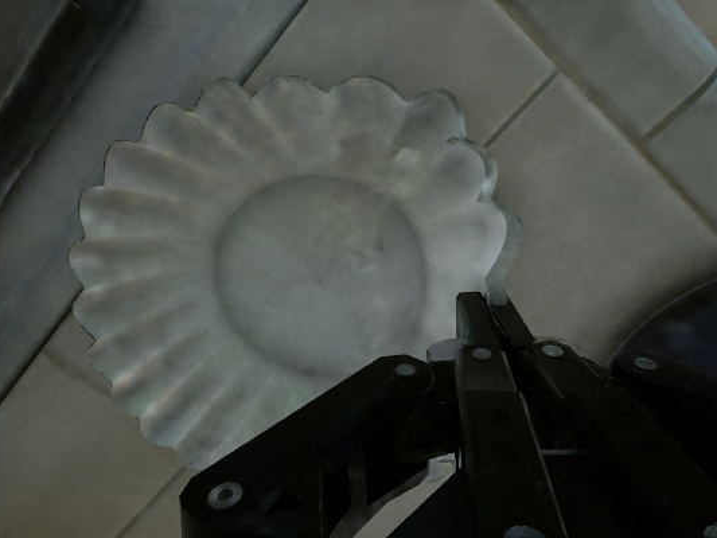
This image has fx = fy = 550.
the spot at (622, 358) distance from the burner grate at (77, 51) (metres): 0.199
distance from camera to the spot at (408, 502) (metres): 0.260
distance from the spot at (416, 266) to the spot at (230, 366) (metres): 0.084
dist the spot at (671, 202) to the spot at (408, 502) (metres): 0.175
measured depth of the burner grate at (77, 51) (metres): 0.195
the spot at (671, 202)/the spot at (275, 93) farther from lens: spot at (671, 202)
